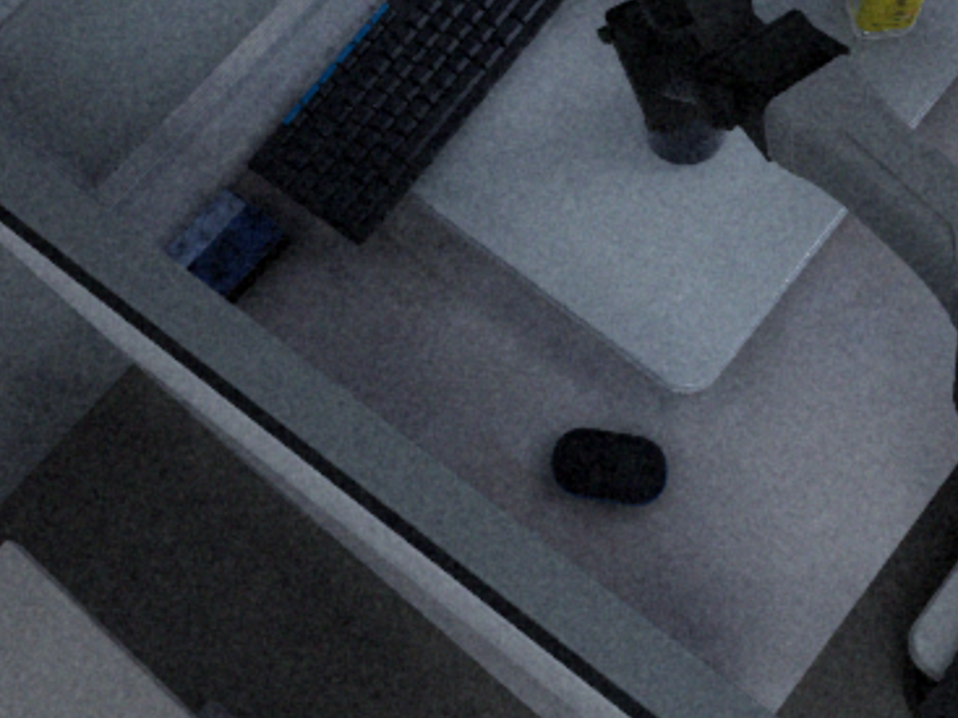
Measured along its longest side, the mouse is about 9.5 centimetres.
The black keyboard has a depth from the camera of 122.3 centimetres.
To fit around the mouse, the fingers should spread 5.9 centimetres.
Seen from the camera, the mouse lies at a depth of 111.7 centimetres.
